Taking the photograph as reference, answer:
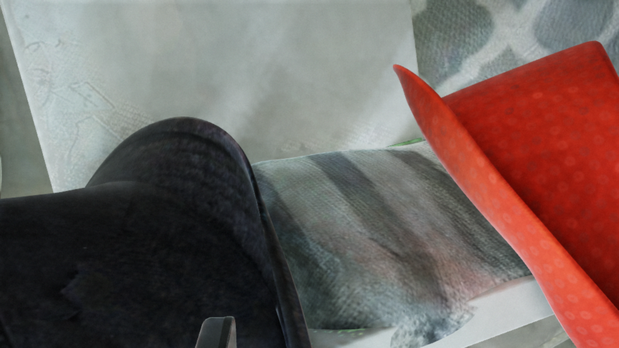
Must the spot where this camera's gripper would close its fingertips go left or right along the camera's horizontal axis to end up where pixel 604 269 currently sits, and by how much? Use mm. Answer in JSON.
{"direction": "right", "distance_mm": 94}

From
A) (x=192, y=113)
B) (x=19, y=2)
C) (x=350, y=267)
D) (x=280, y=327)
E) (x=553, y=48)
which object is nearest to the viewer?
(x=280, y=327)

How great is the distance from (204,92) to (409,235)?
0.21 metres

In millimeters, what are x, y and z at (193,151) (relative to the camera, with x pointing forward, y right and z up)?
(339, -55, 11)

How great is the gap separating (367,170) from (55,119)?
0.663ft

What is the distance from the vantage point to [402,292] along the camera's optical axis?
0.29 meters

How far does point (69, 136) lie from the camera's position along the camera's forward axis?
0.45m

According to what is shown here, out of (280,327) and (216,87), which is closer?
(280,327)

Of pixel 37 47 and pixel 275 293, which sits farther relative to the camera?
pixel 37 47

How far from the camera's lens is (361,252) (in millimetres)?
302

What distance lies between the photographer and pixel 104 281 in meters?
0.26

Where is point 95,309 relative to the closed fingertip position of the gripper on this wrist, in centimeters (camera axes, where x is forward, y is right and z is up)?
(8.1, -10.1, -1.0)

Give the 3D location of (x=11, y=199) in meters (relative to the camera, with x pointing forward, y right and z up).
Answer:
(0.294, -0.122, -0.010)

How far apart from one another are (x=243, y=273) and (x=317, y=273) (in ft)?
0.12

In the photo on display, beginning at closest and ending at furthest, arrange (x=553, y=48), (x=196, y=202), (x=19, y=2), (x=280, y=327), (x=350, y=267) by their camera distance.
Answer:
(x=280, y=327)
(x=350, y=267)
(x=196, y=202)
(x=19, y=2)
(x=553, y=48)

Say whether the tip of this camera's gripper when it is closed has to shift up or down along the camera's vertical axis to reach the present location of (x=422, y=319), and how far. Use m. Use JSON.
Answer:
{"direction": "down", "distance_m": 0.021}

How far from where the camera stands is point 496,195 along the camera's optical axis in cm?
27.9

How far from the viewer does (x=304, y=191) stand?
1.171ft

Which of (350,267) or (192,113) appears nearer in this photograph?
(350,267)

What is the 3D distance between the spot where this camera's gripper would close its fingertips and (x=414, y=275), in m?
0.13

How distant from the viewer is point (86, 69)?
0.45 meters

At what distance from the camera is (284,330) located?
0.859 ft

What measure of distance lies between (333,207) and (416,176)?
0.206 feet

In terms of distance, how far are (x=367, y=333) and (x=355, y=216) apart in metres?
0.07

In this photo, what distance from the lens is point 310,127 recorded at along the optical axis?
0.51 m

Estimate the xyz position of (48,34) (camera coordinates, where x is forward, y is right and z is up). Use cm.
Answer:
(43.6, -15.9, 8.5)
